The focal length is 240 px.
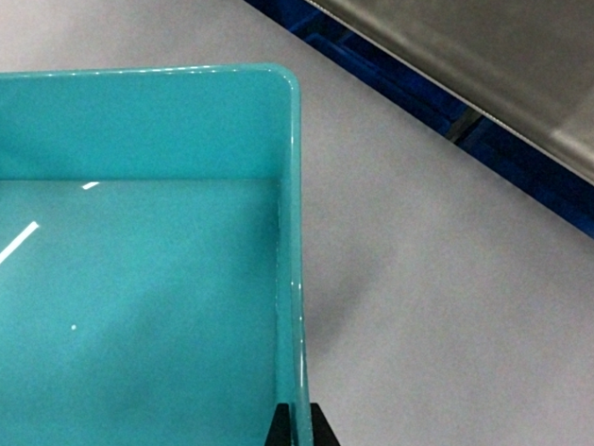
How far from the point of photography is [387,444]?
0.213m

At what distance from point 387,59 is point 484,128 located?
0.510 meters

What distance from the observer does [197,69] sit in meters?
0.087

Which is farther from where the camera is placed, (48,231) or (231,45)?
(231,45)

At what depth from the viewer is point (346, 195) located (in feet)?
0.822

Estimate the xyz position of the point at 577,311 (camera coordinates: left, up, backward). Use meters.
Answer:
(-0.241, -0.076, -0.239)

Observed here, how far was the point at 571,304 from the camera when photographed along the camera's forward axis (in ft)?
0.786

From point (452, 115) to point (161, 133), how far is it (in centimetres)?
63.8

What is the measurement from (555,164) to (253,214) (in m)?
0.844

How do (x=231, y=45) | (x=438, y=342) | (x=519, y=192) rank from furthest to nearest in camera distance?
(x=231, y=45) → (x=519, y=192) → (x=438, y=342)

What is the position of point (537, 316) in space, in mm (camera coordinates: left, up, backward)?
(-208, -80, -237)

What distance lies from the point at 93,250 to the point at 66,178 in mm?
65

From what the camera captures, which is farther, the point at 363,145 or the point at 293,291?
the point at 363,145

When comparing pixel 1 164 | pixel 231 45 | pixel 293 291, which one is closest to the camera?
pixel 293 291

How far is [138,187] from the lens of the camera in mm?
170

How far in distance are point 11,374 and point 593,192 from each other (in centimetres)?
105.0

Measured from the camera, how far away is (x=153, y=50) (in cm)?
27.6

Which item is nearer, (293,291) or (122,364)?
(293,291)

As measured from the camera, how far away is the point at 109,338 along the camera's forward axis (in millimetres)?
150

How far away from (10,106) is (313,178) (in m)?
0.217

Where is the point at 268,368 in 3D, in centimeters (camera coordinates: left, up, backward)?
(2.0, -9.0, -15.3)

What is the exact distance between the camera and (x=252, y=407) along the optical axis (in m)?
0.148

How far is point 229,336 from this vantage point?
0.155 metres
